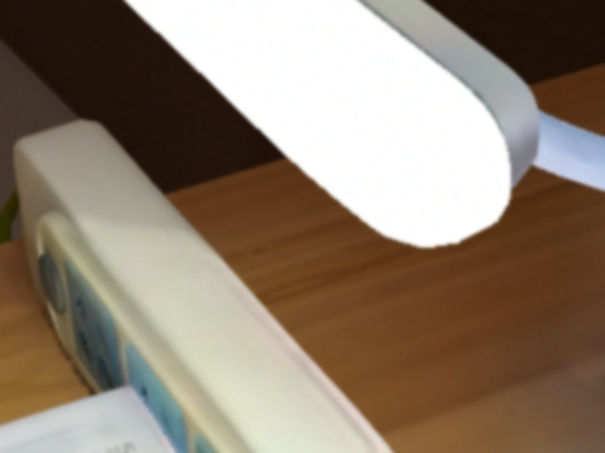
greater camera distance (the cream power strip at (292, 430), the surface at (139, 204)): the surface at (139, 204)
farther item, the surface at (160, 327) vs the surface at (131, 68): the surface at (131, 68)
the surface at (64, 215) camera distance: 566mm
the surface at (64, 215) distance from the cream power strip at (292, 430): 118mm
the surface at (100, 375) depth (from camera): 557mm
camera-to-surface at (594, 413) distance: 580mm
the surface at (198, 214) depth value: 666mm
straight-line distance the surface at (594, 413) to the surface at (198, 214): 151mm
